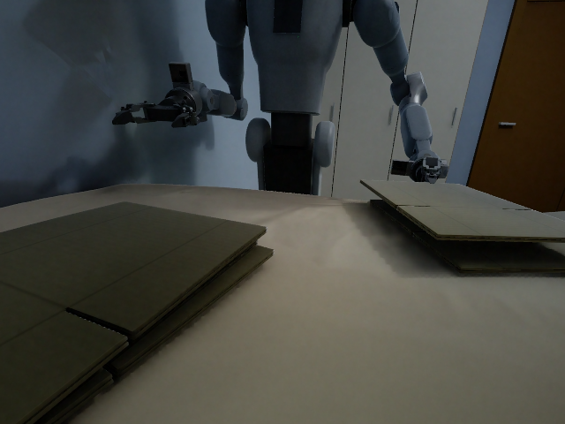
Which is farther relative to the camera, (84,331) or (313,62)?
(313,62)

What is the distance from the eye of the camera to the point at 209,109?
72.9 centimetres

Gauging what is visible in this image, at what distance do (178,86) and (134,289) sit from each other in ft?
2.00

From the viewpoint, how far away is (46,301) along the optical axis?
0.17 meters

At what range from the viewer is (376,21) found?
67.4 cm

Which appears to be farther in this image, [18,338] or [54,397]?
[18,338]

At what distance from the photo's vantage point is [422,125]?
0.80m

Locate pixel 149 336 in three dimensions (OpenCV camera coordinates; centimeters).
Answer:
(-8.3, 7.9, 17.0)

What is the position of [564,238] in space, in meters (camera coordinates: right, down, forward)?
(0.311, 0.029, 0.276)

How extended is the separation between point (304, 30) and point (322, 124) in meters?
0.24

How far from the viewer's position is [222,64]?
888 mm

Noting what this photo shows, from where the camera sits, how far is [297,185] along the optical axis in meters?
0.85

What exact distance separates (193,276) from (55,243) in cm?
14.2

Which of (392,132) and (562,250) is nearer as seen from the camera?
(562,250)

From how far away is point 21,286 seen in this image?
0.18 meters

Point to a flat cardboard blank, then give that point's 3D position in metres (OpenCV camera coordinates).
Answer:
(209, 291), at (-0.058, 0.065, 0.215)

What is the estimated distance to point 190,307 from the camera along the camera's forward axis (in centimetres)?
19.7

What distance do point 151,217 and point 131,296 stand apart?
0.15 m
